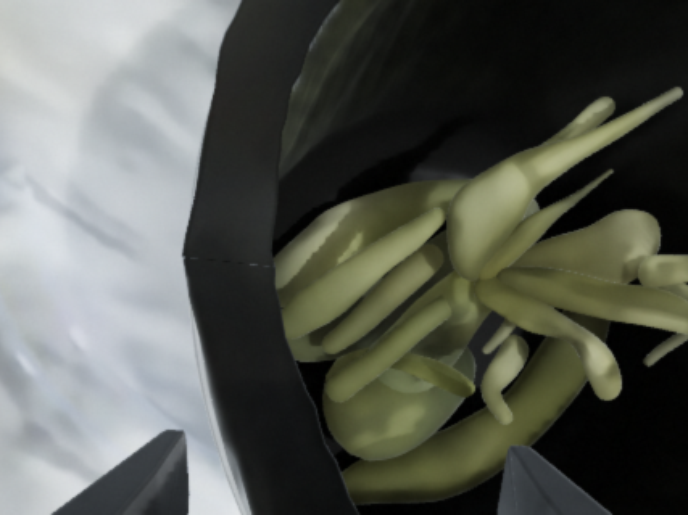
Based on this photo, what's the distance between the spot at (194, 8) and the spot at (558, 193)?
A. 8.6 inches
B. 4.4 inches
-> A
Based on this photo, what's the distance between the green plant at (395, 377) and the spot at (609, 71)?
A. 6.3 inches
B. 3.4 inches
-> A
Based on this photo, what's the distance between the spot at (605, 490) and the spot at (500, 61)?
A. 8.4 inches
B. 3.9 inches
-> A
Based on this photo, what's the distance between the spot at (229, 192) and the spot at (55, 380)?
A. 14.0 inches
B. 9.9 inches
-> B
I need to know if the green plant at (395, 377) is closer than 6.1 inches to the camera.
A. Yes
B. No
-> B
